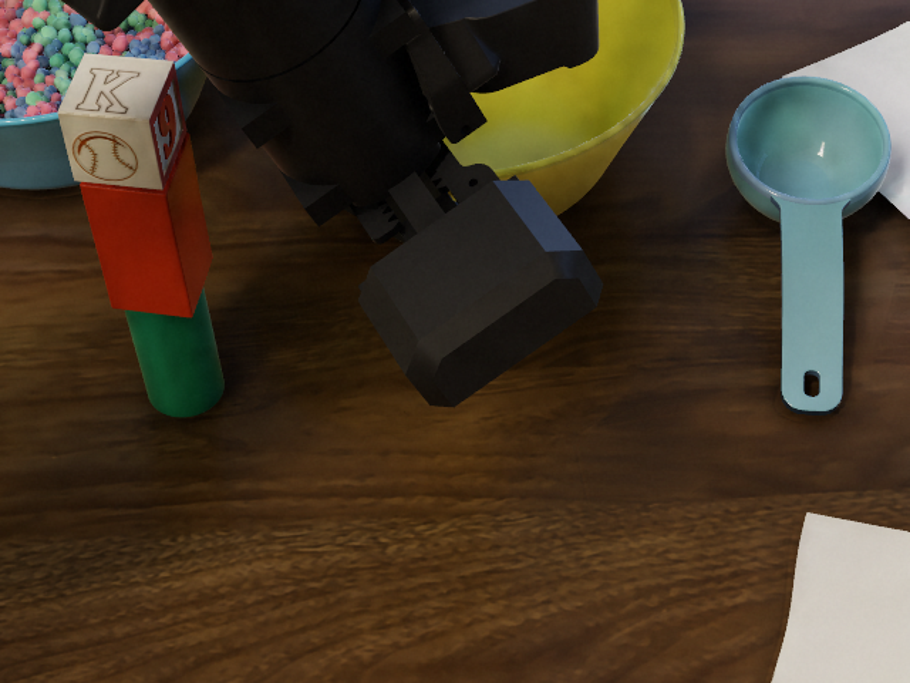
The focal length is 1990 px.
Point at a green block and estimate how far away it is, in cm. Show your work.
Pixel: (165, 343)
Edges: (140, 368), (217, 347)
Apparent span = √((217 - 140)² + (368 - 347)²) = 80 px
Real span ≈ 2.8 cm
Distance = focal length · real span / apparent span = 1990 · 2.8 / 80 = 69.7 cm
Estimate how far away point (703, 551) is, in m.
0.677
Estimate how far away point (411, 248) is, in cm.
57.8
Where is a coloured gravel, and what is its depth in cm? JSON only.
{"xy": [47, 41], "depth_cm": 80.6}
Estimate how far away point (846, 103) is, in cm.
77.8
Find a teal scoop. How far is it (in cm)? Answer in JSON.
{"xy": [784, 135], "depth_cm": 79.2}
